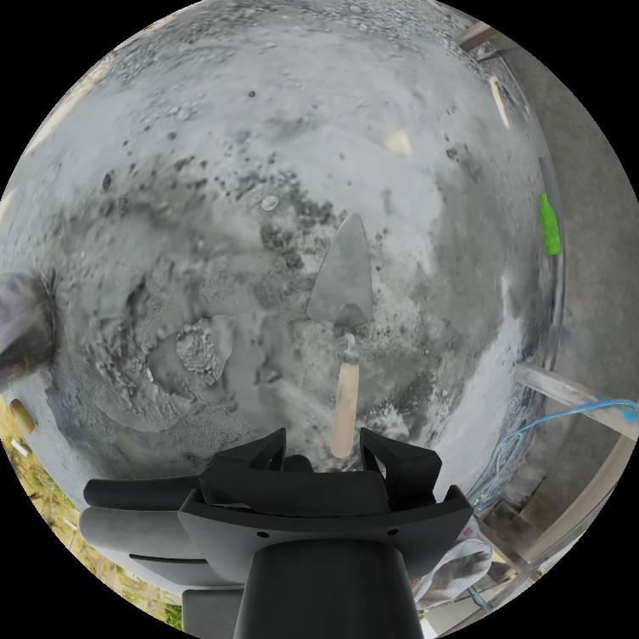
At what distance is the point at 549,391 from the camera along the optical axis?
45.6 centimetres

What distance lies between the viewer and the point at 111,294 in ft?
0.819

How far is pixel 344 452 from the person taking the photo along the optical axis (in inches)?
11.90

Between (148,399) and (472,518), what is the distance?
1.256 m

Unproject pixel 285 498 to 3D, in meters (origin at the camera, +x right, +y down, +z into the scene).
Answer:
(-0.012, 0.062, 0.064)

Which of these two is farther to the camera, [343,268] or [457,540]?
[457,540]

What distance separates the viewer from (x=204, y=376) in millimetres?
322

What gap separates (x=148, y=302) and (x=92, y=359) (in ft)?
0.509

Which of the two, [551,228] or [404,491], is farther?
[551,228]

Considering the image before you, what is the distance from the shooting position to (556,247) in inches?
19.53

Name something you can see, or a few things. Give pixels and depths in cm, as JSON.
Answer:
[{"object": "hand trowel", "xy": [339, 277], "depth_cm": 35.2}, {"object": "wooden post", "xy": [556, 389], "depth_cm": 43.0}]

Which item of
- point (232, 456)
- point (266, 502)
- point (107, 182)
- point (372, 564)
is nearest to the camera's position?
point (372, 564)

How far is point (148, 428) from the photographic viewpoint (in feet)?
1.010

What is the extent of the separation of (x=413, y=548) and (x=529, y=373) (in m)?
0.816

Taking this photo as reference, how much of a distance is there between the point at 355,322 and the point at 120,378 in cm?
40.2

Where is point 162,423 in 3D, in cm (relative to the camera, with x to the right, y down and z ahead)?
(-27.2, 18.1, 31.5)

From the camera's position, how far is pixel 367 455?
5.28 inches

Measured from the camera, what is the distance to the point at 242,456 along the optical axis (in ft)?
0.273
